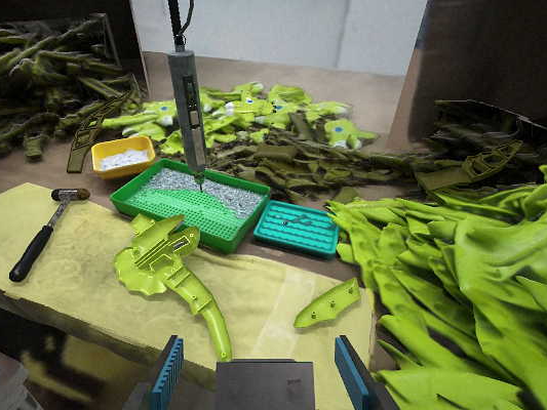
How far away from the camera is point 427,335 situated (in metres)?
0.390

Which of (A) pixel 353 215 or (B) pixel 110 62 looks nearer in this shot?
(A) pixel 353 215

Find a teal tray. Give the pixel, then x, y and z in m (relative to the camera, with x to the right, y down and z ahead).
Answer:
(321, 238), at (0.075, 0.053, 0.508)

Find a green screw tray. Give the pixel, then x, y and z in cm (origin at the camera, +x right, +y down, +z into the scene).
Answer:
(212, 219), at (-10.4, 2.5, 53.3)

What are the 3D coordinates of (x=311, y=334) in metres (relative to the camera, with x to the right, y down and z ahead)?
(0.045, 0.157, 0.387)

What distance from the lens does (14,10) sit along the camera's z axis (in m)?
1.137

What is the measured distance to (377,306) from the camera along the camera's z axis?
42.2 cm

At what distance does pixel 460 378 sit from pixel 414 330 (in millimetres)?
65

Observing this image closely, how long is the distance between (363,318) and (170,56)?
1.306 ft

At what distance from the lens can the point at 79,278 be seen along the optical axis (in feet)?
1.424

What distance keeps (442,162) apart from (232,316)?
0.459m

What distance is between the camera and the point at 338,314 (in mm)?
411

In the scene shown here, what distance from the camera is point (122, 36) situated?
1.300 m

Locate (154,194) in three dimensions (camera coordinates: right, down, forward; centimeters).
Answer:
(-22.5, -2.0, 58.3)

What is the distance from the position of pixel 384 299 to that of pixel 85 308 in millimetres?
389

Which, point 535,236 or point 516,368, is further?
point 535,236

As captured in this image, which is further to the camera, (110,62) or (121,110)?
(110,62)

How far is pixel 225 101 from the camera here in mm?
905

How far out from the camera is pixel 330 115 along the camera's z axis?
2.895ft
